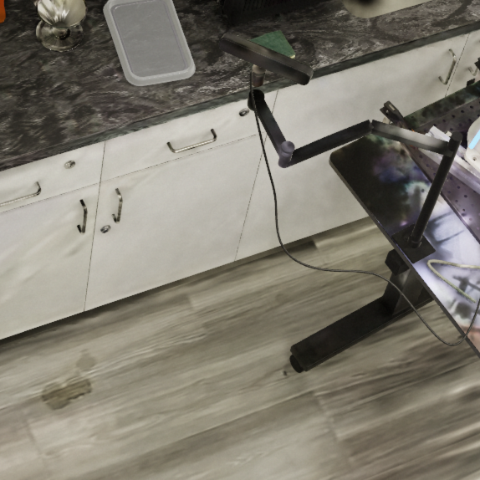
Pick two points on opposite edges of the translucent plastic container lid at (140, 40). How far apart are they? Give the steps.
True size ≈ 14.8 cm
Edge pixels: (116, 49), (181, 27)
Apparent size = √((181 - 116)² + (49 - 27)²) = 69 px
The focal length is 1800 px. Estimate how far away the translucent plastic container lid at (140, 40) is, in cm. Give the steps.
Depth = focal length × true size / apparent size = 1800 × 14.8 / 69 = 386.1 cm
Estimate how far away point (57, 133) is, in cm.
363.6
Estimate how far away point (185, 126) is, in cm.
381.1
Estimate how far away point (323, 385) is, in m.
4.438
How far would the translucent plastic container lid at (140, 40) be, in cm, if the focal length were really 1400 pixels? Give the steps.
Depth = focal length × true size / apparent size = 1400 × 14.8 / 69 = 300.3 cm
